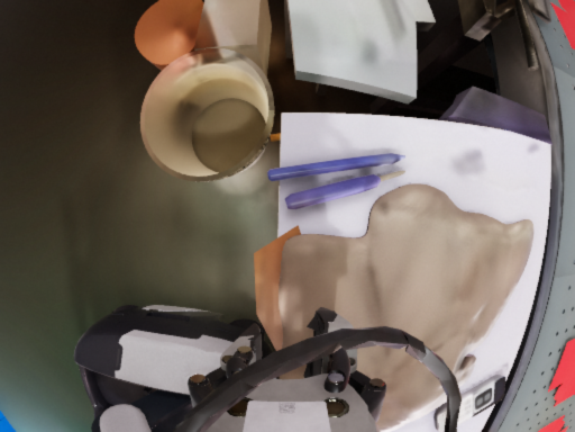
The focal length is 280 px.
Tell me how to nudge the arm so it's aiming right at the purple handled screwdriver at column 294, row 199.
Jog 0.7 cm right and 10.1 cm up.
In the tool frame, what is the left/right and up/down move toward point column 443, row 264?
The sideways and vertical offset from the gripper's axis to point column 443, row 264 is 13.1 cm right and 4.8 cm up.
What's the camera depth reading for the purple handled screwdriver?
About 20.0 cm from the camera.
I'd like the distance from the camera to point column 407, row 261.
20.9 cm, roughly.
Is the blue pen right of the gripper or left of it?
Right.
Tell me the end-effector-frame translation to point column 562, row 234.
You'd move 31.0 cm right, 6.7 cm up and 1.7 cm forward.
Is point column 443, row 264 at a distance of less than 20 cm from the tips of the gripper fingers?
yes
